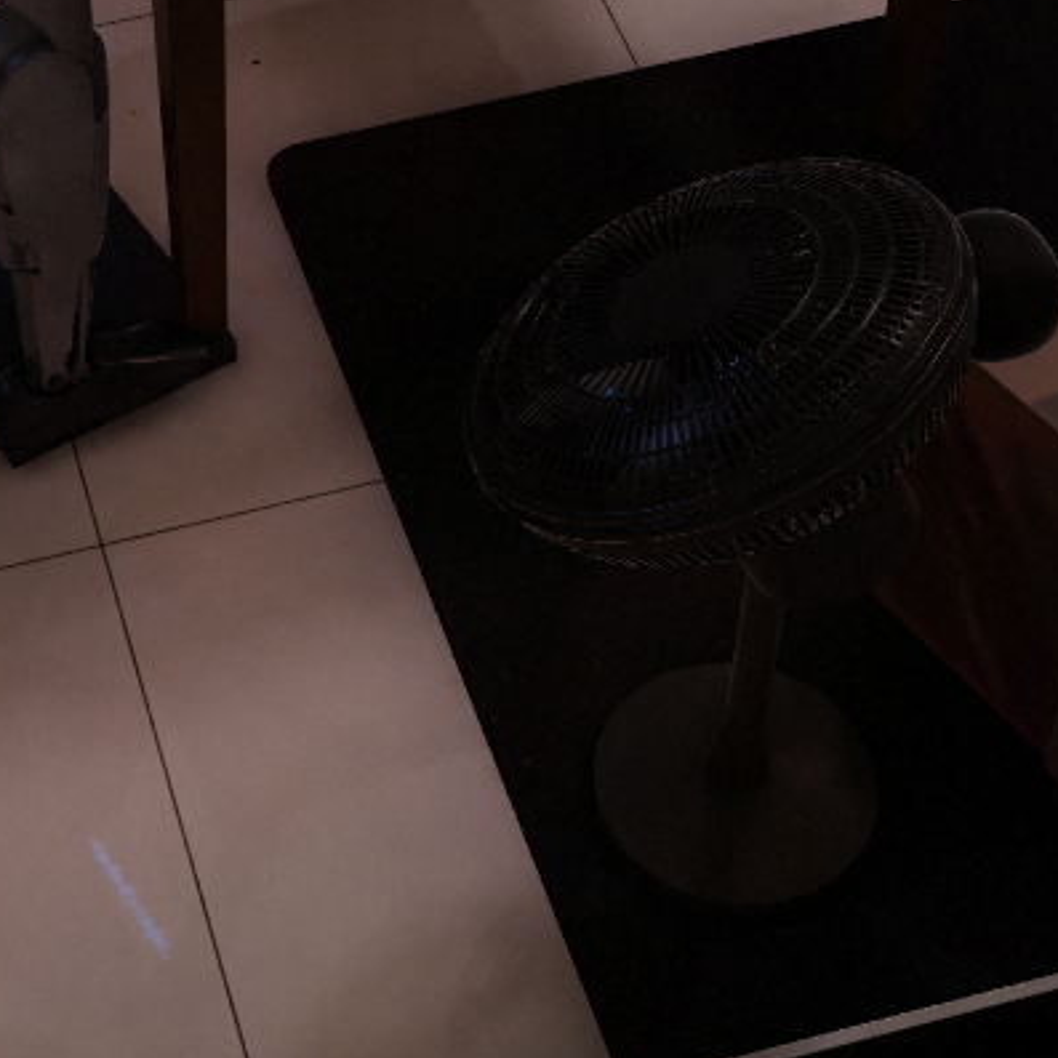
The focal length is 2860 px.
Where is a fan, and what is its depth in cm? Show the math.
Position in the image: (851, 369)
Edge pixels: (464, 417), (889, 575)
Apparent size = √((889 - 464)² + (575 - 417)²) = 453 px
Real size ≈ 28.7 cm
Depth = focal length · real size / apparent size = 2860 · 28.7 / 453 = 181.2 cm
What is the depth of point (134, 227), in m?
2.540
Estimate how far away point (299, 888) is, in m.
2.118
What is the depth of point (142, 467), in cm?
239.3
